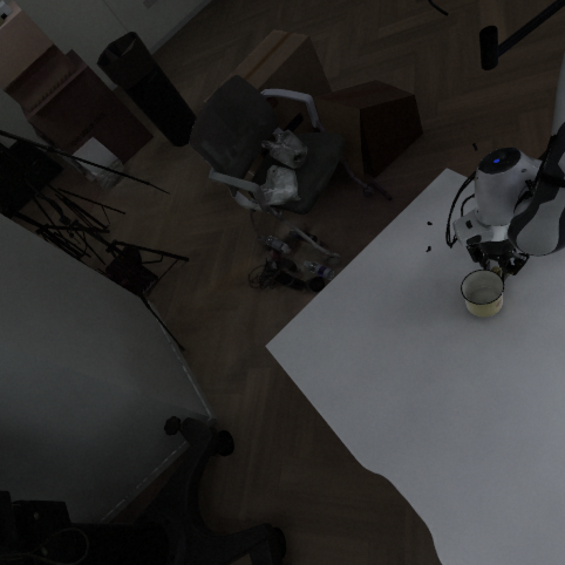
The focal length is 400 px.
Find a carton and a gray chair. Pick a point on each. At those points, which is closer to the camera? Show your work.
Carton: at (386, 131), depth ≈ 216.0 cm
Gray chair: at (227, 110), depth ≈ 191.6 cm
Depths: 191.6 < 216.0
Closer to the camera: gray chair
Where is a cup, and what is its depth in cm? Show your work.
Pixel: (483, 291)
Edge pixels: (479, 269), (488, 316)
Span in the image = √((488 − 479)² + (316 − 269)²) = 48 px
Actual span ≈ 11.8 cm
Depth = focal length × actual span / span in the image = 400 × 11.8 / 48 = 98.3 cm
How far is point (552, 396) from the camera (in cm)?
86.2
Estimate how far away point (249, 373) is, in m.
2.094
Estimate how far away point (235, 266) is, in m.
2.490
